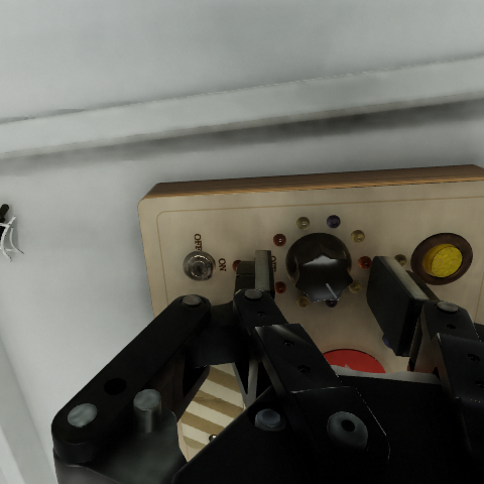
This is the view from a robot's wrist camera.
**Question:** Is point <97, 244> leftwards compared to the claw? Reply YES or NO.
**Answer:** YES.

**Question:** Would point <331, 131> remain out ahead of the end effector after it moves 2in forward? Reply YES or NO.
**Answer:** NO.

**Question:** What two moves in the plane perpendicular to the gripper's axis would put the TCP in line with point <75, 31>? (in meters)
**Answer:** 0.110m left, then 0.095m up.

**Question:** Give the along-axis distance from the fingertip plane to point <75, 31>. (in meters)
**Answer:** 0.042m.

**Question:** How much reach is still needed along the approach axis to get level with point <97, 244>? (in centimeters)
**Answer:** 3.5cm.

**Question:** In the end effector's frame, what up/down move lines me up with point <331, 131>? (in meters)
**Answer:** 0.053m up.

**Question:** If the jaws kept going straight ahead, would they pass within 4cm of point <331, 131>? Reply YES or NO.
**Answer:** NO.

